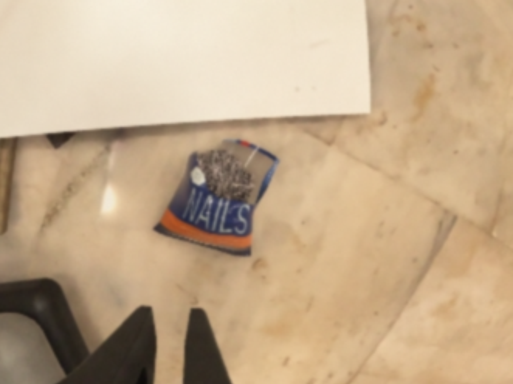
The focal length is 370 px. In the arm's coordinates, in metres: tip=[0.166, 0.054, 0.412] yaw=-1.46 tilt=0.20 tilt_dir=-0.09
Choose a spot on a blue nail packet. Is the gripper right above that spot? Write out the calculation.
Blue nail packet: pixel (216, 214)
Going straight down, the gripper lands at: (195, 136)
Error right in the picture ~ 0.024 m
Error up in the picture ~ -0.084 m
Picture right, in the arm's axes = (cos(yaw), sin(yaw)) = (cos(-1.46), sin(-1.46)) = (0.111, -0.994)
Picture up, in the arm's axes = (-sin(yaw), cos(yaw)) = (0.994, 0.111)
Move = error right * picture right + error up * picture up = 0.024 * (0.111, -0.994) + (-0.084) * (0.994, 0.111) = (-0.081, -0.033) m
Target = tip + move = (0.166, 0.054) + (-0.081, -0.033) = (0.085, 0.021) m
Length of the move = sqrt((-0.081)**2 + (-0.033)**2) = 0.087 m
Lined up (within 0.02 m)? 0.087 >= 0.02, so no
